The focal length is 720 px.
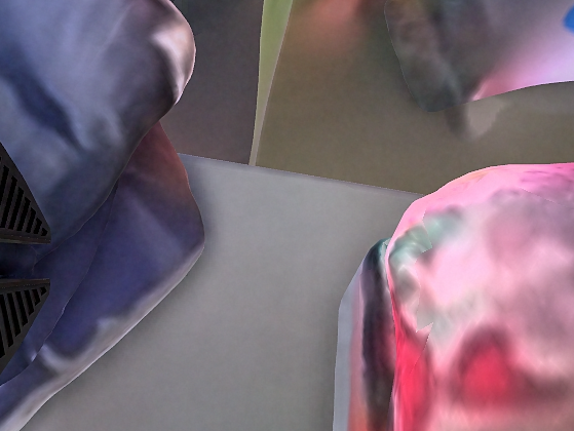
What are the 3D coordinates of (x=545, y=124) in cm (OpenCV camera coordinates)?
(20.9, -7.3, 59.0)

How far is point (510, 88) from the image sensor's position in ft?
1.96

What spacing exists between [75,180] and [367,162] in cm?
36.2

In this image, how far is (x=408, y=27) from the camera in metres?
0.55

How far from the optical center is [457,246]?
0.16 metres

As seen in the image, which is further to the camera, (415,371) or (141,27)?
(141,27)

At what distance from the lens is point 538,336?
0.482 ft

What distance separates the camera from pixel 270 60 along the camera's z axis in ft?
2.30

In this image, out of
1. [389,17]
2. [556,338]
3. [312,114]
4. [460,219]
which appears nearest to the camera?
[556,338]

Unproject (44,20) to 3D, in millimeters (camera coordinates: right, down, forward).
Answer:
(-79, -64, 232)

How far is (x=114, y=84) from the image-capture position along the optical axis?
22.6cm

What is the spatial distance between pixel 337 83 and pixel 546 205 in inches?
17.35

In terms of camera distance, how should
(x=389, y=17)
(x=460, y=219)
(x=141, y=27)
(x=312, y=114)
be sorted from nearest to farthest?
(x=460, y=219), (x=141, y=27), (x=389, y=17), (x=312, y=114)

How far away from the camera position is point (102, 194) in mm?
231

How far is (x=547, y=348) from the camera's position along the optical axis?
145 millimetres

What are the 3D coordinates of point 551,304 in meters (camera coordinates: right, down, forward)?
(0.054, 0.018, 0.150)

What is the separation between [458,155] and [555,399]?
44.7 centimetres

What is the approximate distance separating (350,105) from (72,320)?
39.4cm

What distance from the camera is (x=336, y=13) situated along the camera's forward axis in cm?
62.2

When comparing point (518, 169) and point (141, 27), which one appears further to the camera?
point (141, 27)

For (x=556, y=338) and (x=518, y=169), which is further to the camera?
(x=518, y=169)

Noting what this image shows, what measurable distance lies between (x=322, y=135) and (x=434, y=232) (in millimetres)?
407

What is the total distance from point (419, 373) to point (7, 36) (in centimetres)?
17.3
